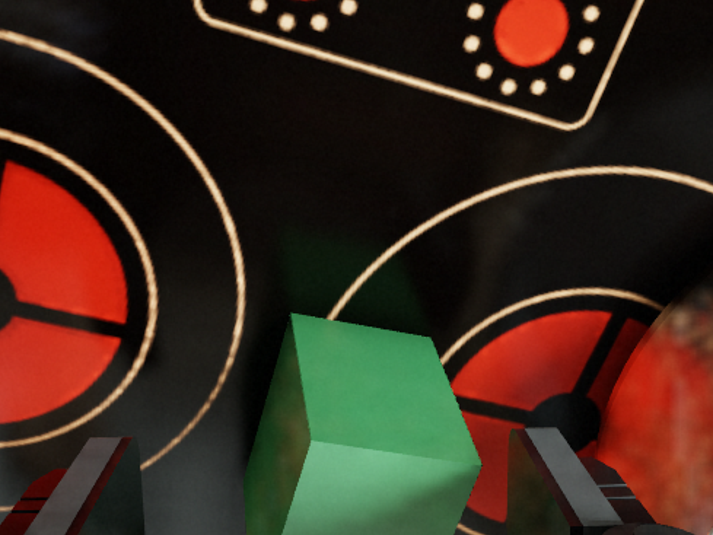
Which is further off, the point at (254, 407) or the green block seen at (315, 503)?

The point at (254, 407)

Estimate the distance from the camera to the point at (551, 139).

6.3 inches

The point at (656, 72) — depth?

6.2 inches

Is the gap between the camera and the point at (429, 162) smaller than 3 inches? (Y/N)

N

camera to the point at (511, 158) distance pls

6.4 inches

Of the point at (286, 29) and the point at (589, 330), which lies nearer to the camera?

The point at (286, 29)

